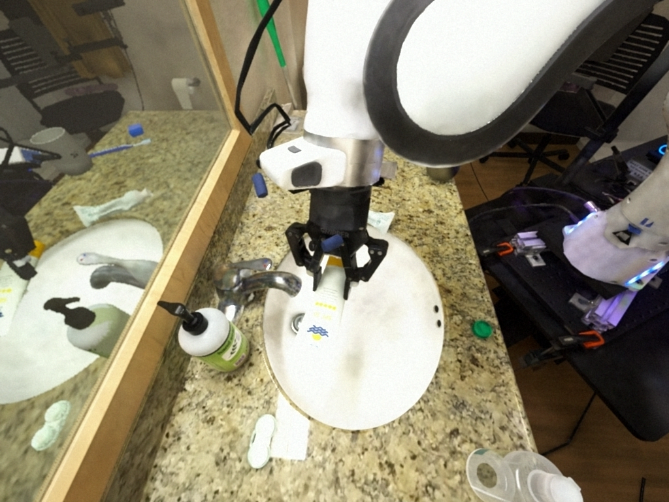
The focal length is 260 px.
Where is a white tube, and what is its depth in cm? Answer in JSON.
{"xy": [323, 313], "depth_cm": 37.5}
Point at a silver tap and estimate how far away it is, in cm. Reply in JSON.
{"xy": [225, 276], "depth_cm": 43.9}
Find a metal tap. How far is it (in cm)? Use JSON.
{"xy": [228, 304], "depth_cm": 49.4}
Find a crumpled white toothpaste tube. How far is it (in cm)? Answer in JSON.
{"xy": [383, 219], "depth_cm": 60.0}
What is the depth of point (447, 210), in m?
0.649
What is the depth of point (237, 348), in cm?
41.5
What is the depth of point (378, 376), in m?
0.543
